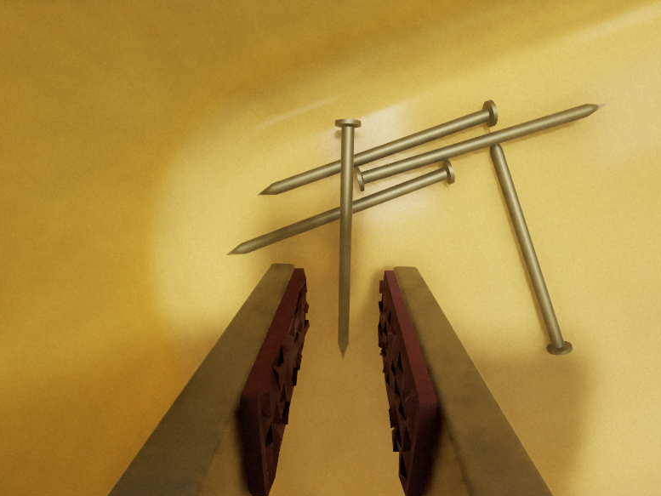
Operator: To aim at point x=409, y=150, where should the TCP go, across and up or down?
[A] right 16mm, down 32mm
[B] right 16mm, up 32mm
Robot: B
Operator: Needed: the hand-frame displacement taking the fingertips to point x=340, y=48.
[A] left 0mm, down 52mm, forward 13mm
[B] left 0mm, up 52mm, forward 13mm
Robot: B
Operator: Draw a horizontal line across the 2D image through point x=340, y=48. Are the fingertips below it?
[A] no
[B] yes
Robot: B
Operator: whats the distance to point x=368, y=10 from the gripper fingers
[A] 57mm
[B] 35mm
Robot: A
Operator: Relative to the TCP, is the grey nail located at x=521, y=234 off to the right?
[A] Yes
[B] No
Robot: A
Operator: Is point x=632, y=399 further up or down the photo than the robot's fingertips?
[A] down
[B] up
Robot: A
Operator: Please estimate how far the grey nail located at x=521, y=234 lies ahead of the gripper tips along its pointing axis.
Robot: 12mm
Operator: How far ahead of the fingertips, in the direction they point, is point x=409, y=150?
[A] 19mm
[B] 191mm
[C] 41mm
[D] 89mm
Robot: A
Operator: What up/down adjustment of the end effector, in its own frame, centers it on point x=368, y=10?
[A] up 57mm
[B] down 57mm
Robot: A
